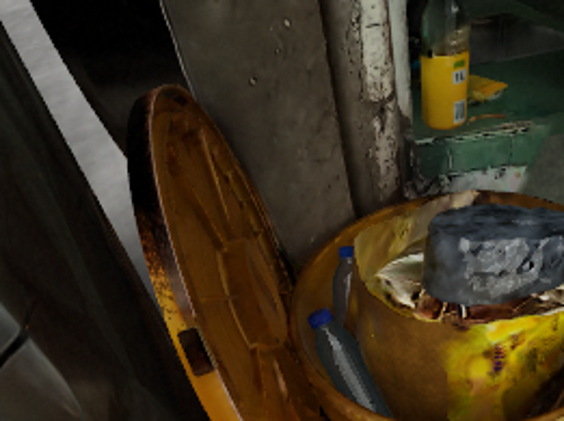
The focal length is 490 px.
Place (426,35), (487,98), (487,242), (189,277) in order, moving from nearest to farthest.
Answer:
(189,277) < (487,242) < (426,35) < (487,98)

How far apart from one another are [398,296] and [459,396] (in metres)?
0.145

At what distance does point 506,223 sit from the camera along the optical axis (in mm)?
541

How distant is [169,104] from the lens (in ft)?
1.778

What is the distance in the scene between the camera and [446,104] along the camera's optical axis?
3.012 ft

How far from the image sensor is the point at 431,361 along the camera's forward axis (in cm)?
46.4

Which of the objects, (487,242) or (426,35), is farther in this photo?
(426,35)

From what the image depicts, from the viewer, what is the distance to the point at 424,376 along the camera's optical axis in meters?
0.483

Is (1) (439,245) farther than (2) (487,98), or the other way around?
(2) (487,98)

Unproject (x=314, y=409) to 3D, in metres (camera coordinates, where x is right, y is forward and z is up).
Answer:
(0.044, 0.622, -0.266)

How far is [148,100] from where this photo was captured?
441 millimetres

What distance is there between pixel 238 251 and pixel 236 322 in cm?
7.6

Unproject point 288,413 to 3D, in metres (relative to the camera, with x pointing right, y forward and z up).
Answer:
(0.008, 0.521, -0.227)

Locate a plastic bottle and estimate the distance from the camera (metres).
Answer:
(446,48), 0.877 metres

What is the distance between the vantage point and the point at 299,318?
24.06 inches

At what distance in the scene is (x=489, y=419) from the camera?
50.4 centimetres

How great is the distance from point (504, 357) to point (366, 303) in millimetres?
161

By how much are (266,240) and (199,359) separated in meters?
0.424
